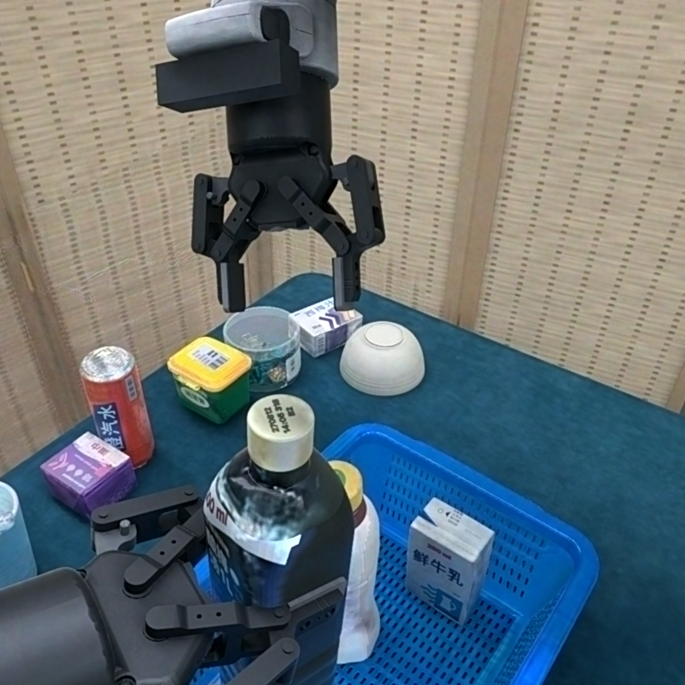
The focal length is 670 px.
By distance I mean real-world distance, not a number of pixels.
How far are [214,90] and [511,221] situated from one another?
38.33 inches

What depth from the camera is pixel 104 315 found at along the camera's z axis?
54.67 inches

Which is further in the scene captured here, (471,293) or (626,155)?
(471,293)

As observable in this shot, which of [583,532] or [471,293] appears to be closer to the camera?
[583,532]

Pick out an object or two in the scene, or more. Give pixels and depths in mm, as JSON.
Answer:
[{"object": "white box", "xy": [452, 580], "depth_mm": 594}, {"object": "white bowl", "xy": [378, 355], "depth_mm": 866}, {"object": "purple box", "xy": [109, 480], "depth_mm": 709}, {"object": "blue basket", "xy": [556, 610], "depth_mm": 526}, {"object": "red can", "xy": [112, 397], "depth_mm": 698}]

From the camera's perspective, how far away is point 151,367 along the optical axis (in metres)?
1.532

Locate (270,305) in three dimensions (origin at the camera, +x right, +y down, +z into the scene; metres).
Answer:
(-0.113, -0.058, 1.044)

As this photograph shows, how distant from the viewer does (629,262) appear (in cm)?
123.7

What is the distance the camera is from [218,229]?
20.38 inches

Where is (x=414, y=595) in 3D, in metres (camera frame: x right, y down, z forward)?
(0.070, 0.247, 0.644)

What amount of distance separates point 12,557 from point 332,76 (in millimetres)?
501

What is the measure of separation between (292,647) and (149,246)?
118.8 cm

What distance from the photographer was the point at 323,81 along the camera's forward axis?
460 mm

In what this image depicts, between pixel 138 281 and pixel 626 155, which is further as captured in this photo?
pixel 138 281

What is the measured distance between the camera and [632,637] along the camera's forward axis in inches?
24.32

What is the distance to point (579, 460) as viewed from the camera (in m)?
0.794

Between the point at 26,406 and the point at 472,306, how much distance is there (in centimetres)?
94.8

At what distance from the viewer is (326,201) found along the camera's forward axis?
1.560ft
